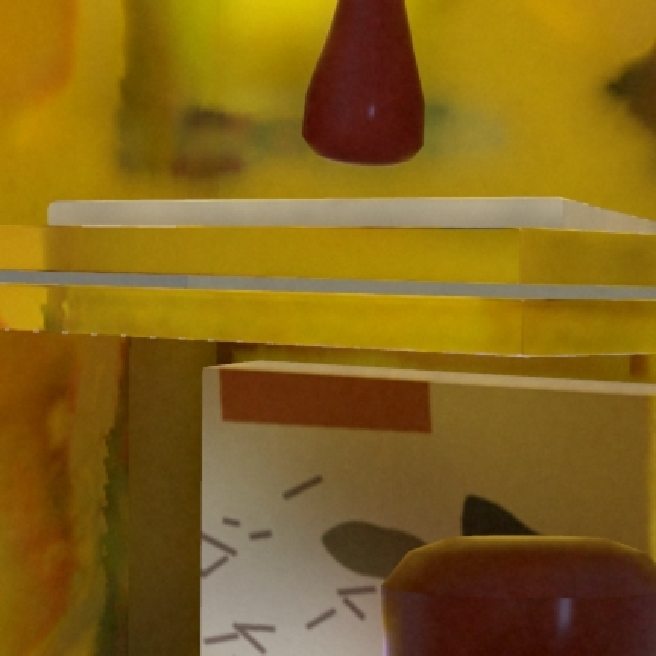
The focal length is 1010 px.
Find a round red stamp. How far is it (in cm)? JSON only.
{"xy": [362, 82], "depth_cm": 20.9}
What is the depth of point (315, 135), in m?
0.214
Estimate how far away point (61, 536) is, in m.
0.211
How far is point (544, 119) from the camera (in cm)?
22.1
